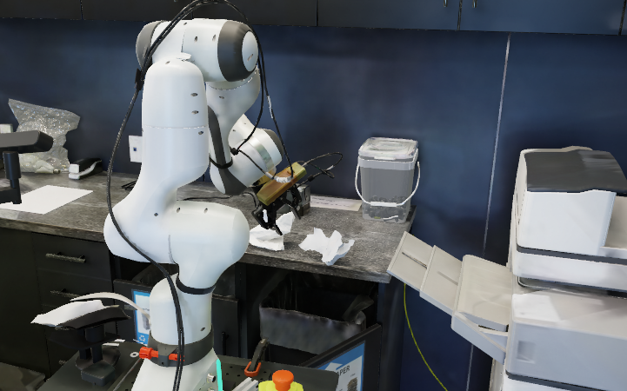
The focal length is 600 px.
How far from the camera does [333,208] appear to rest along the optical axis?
2226mm

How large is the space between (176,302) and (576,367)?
0.899 metres

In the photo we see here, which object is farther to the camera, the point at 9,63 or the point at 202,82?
the point at 9,63

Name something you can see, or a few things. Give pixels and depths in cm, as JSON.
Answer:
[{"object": "white paper sheet", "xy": [45, 198], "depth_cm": 226.2}, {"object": "clear bucket", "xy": [383, 195], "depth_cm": 206.3}, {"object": "white tissue", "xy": [336, 249], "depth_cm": 172.8}, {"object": "beige stepped panel", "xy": [403, 267], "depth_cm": 162.1}]

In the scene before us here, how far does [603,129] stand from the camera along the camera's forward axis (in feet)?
6.644

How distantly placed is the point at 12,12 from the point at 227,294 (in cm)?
131.3

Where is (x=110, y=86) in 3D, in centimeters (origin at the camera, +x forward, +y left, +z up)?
(251.1, 85.0, 45.8)

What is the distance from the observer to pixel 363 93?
7.274ft

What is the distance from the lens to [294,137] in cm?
234.5

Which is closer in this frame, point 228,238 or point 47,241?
point 228,238

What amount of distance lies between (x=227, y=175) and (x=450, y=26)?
0.860 meters

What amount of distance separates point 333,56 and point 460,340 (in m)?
1.214

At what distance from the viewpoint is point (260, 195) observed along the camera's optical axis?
57.45 inches

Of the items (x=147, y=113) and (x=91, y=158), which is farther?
(x=91, y=158)

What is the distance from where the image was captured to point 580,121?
203.7cm

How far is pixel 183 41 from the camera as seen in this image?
3.329 ft

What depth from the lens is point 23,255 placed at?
6.903 feet

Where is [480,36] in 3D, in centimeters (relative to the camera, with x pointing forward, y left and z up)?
(204.8, -56.6, 53.8)
